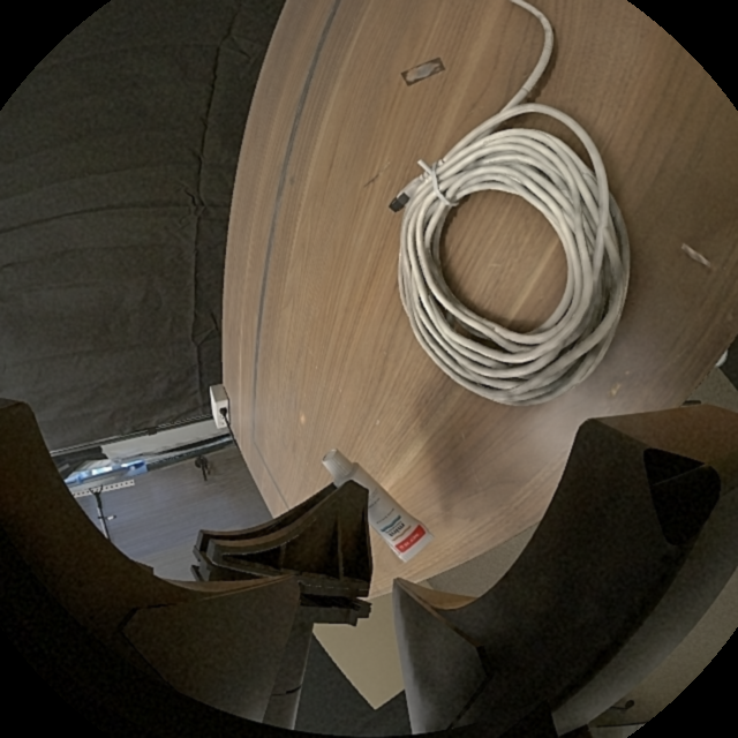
Give the depth of the point at 618,166 relative to the camera. (Unit: millimeters)
97 mm
Who's closer to the camera, the toothpaste tube located at 407,540 or the white box located at 220,411?
The toothpaste tube
which is nearer, the point at 418,435 or the point at 268,422
The point at 418,435
I want to know how far the point at 462,565 is from the camera. (Unit: millimeters)
1444 mm
I want the depth gap: how far behind the point at 693,243 is the point at 186,329, in millimeters?
720 mm
Depth of the point at 650,223 from the viewer, in millimeters?
95 mm
Estimate the true distance between the white box located at 220,411 and the point at 462,565. (Unit: millimeters)
1495 mm
